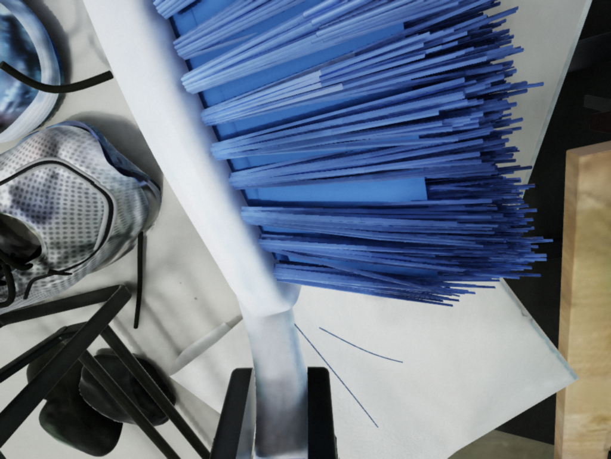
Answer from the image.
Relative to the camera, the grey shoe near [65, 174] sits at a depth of 208 millimetres.
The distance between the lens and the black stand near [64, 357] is 240 millimetres.
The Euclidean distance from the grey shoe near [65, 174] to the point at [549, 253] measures 1288 millimetres.
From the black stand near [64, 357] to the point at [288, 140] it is 270 millimetres.
